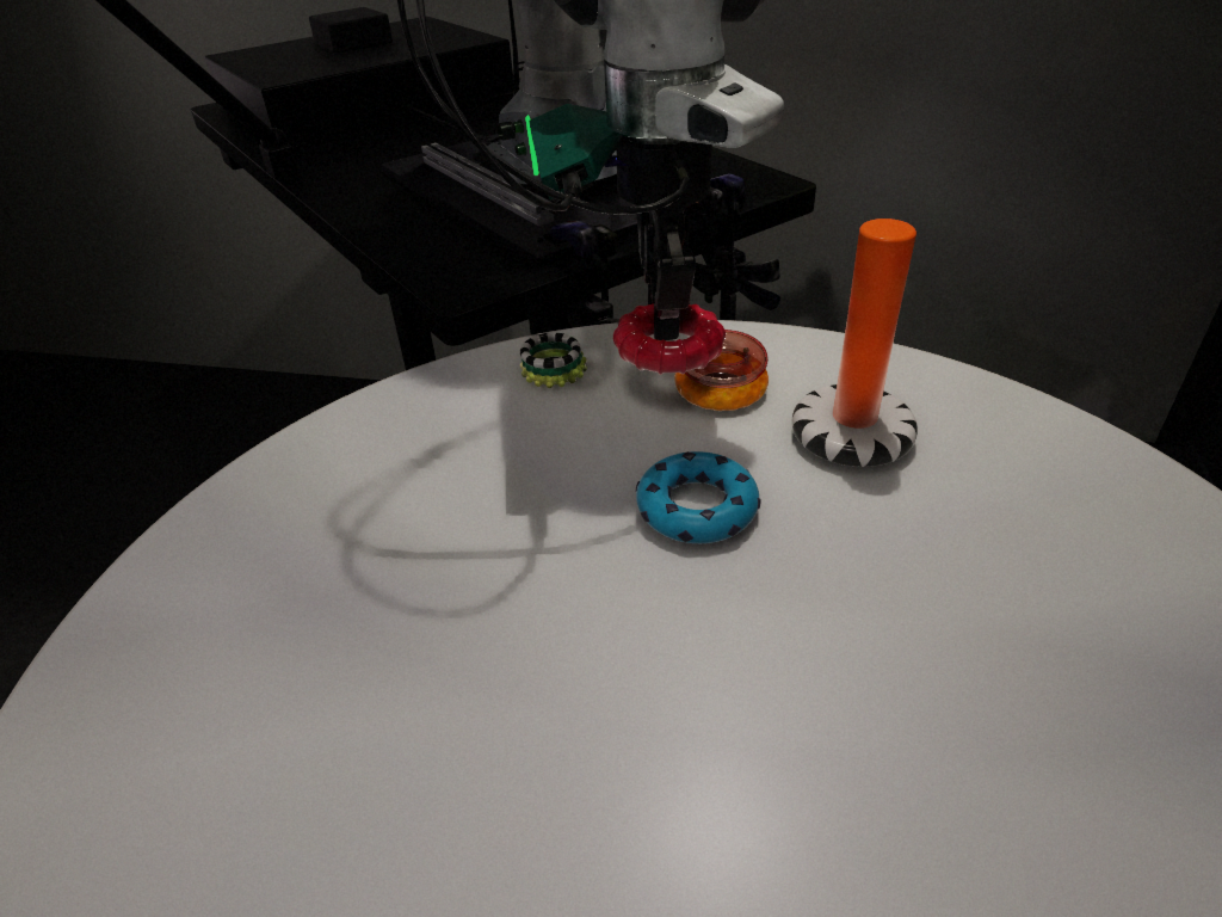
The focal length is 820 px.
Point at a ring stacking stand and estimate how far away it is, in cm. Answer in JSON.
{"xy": [825, 417], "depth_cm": 70.8}
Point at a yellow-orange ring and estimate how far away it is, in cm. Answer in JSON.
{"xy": [707, 398], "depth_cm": 75.0}
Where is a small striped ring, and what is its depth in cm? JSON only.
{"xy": [547, 363], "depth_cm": 79.0}
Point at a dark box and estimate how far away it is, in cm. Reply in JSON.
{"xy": [347, 37], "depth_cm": 153.9}
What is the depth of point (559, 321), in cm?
132.5
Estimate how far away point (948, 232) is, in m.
2.149
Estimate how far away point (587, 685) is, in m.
0.531
